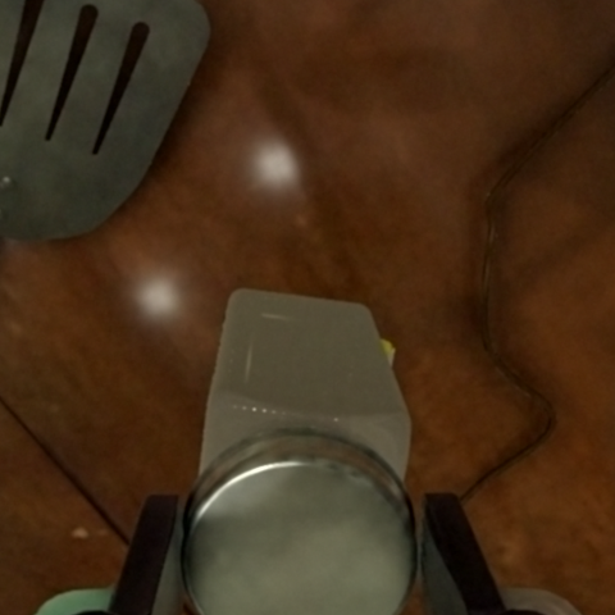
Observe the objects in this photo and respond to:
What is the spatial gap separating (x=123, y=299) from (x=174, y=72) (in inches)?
2.96

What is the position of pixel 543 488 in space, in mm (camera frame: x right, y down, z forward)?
(79, 61, 276)

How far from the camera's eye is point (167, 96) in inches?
8.36

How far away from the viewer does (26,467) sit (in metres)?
0.269

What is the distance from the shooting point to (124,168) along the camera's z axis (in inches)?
8.91

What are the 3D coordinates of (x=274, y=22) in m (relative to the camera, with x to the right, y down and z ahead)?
(-0.009, -0.078, 0.227)

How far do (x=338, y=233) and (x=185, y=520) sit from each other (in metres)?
0.116

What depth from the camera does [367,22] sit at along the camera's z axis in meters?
0.227

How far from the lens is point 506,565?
0.286 m

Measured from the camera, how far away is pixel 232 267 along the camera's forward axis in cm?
24.9

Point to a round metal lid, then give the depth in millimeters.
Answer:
[281,523], 143 millimeters

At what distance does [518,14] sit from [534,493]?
0.152 m

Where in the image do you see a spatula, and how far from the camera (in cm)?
[55, 180], 22.8 cm

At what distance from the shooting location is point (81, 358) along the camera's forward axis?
257mm

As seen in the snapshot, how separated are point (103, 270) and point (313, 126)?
7.7 centimetres

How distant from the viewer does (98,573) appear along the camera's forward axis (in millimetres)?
283
